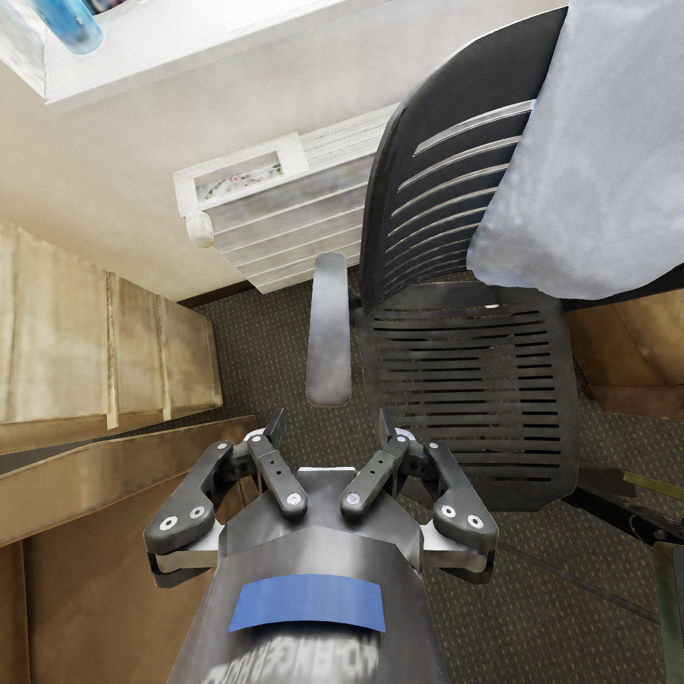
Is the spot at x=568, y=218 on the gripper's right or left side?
Right, no doubt.
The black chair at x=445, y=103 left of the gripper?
no
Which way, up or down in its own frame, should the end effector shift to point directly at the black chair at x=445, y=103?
You'd move up.
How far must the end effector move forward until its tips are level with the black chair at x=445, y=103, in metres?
Looks like 0.063 metres.
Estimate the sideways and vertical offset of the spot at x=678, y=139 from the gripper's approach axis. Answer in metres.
Move 0.322 metres to the right and 0.241 metres up.
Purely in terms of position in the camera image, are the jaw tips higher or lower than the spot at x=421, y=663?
In the camera image, the jaw tips appear higher than the spot at x=421, y=663.
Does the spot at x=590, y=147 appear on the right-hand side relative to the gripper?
yes
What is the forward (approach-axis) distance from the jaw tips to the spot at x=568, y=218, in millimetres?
The spot at x=568, y=218: 104 millimetres.
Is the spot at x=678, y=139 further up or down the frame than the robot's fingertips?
In the frame, the spot at x=678, y=139 appears further up.
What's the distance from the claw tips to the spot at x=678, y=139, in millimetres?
Around 408 millimetres to the spot at x=678, y=139.
